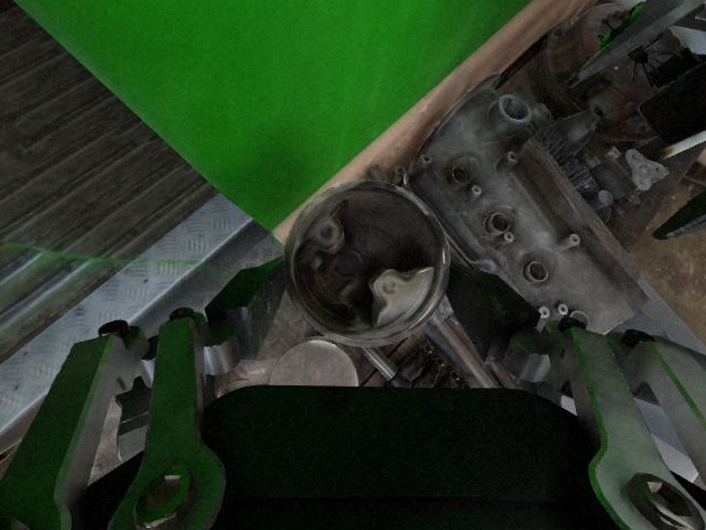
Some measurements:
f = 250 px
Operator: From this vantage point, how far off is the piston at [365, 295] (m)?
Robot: About 0.17 meters.
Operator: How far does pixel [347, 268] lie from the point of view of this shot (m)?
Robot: About 0.17 meters.
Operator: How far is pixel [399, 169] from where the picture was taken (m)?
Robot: Pixel [399, 169] sits about 0.32 meters away.
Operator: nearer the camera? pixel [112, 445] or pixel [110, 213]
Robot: I'd say pixel [112, 445].
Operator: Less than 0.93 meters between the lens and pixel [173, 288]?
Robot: Yes.
